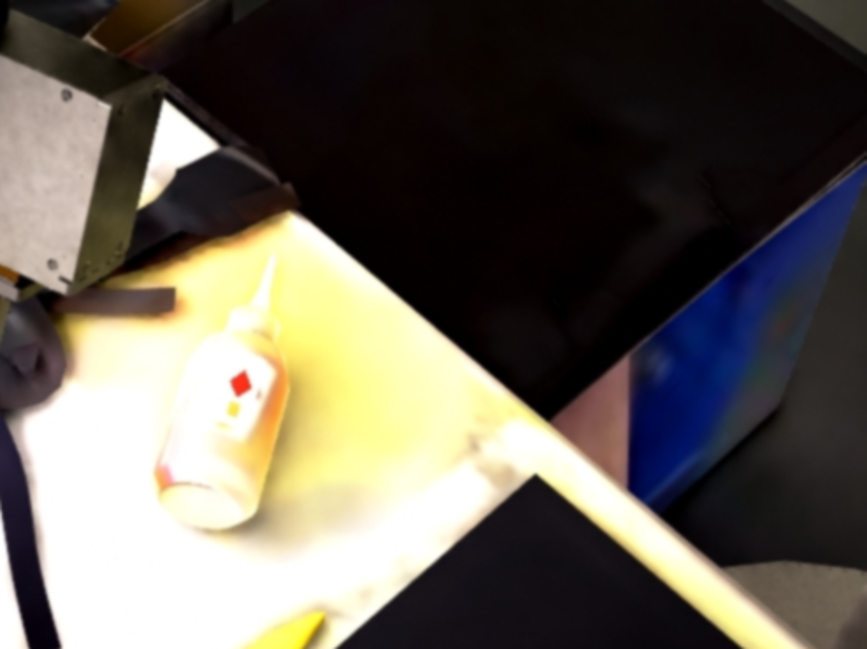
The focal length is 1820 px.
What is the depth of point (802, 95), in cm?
162.3
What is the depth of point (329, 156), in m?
1.567
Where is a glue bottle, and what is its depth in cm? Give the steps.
Position in the image: (236, 400)
Endpoints: (194, 525), (249, 331)
Apparent size = sqrt((249 - 194)**2 + (525 - 331)**2) = 202 px
Physical size ~ 11.6 cm
Depth = focal length * physical size / apparent size = 1820 * 11.6 / 202 = 104.5 cm
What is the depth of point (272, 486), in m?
1.058
